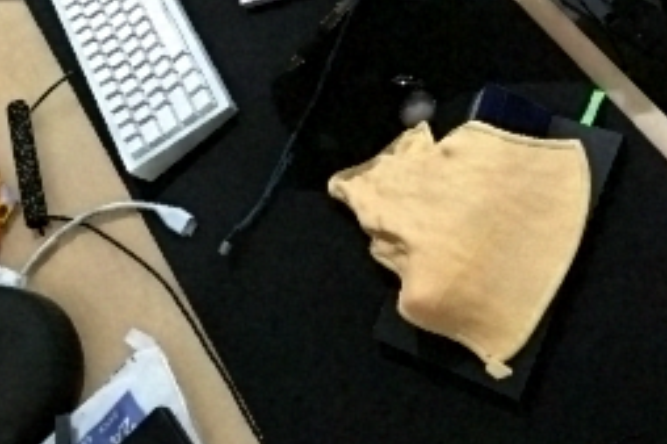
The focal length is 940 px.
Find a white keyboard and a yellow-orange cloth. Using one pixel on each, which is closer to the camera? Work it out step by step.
White keyboard: pixel (164, 95), depth ≈ 90.5 cm
Yellow-orange cloth: pixel (492, 277), depth ≈ 70.0 cm
Depths: 70.0 < 90.5
Closer to the camera: yellow-orange cloth
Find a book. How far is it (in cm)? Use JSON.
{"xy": [521, 379], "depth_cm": 69.9}
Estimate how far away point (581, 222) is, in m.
0.716
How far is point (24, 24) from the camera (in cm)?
106.7
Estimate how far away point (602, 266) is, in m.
0.720
